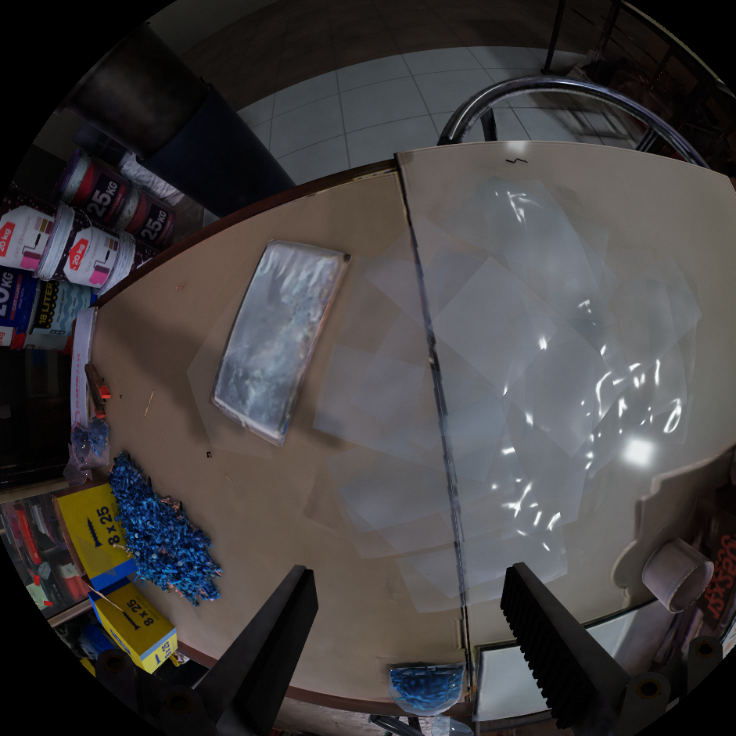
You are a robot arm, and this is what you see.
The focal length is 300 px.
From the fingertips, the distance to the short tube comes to 0.265 metres.
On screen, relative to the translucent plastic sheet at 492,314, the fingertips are lower.
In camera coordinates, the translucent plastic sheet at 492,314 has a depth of 0.194 metres.
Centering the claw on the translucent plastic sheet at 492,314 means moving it 0.059 metres to the right and 0.127 metres up.
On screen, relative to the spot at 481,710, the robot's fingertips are higher.
